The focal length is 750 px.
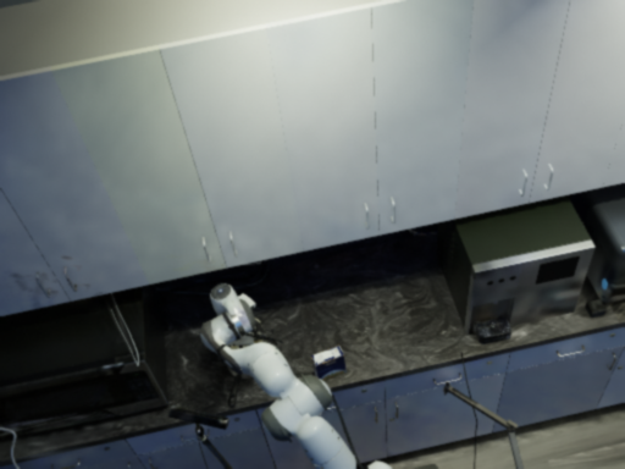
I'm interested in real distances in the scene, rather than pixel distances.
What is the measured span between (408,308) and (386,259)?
0.826 ft

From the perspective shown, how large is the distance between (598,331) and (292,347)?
115.3 centimetres

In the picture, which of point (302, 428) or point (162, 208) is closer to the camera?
point (302, 428)

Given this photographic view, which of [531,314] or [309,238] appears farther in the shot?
[531,314]

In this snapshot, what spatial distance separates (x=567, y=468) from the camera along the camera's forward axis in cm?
333.7

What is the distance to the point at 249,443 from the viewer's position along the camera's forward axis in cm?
297.3

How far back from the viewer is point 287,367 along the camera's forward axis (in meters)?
2.168

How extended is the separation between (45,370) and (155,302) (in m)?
0.516

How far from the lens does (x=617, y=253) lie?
8.556 feet

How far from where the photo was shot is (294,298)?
2.988 meters

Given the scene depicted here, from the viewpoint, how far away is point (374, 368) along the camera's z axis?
108.79 inches

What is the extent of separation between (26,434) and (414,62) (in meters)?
1.894

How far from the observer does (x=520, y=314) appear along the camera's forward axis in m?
2.760

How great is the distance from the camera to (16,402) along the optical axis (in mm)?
2526

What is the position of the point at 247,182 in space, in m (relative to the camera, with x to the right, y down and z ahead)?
(-0.196, -0.156, 2.244)

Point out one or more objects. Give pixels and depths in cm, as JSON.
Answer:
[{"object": "cupboard door", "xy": [171, 208], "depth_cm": 226.5}, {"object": "drawer", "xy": [186, 437], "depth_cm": 282.7}, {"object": "blue cardboard box", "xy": [328, 365], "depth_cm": 268.2}]

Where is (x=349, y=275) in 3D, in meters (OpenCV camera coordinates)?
(0.151, 0.166, 3.034)

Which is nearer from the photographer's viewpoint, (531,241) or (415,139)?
(415,139)
